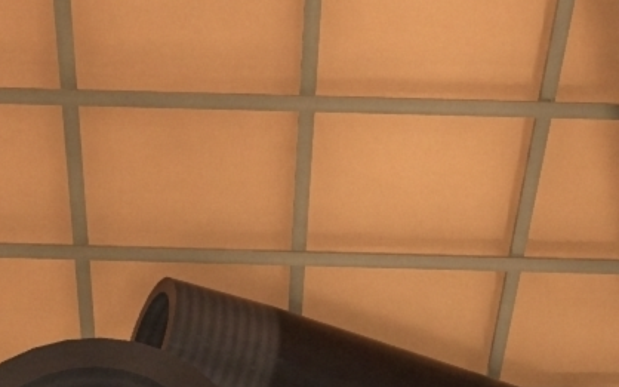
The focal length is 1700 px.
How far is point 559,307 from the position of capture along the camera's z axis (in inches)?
10.48

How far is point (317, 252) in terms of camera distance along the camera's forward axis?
0.249 metres

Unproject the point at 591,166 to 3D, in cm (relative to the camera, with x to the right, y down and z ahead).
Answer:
(4.0, -0.4, 24.3)

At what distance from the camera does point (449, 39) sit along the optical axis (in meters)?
0.226

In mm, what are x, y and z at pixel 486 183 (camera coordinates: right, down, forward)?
(25, -2, 246)

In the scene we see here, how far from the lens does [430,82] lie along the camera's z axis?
0.759ft

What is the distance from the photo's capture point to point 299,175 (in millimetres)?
238

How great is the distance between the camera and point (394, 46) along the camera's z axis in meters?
0.226

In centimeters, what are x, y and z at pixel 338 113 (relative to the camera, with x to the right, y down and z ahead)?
(0.4, -1.1, 23.6)

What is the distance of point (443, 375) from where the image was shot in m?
0.259

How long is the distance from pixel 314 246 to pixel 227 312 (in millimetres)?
18

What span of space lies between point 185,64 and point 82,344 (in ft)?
0.407

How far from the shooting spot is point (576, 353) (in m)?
0.275

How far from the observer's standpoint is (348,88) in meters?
0.232
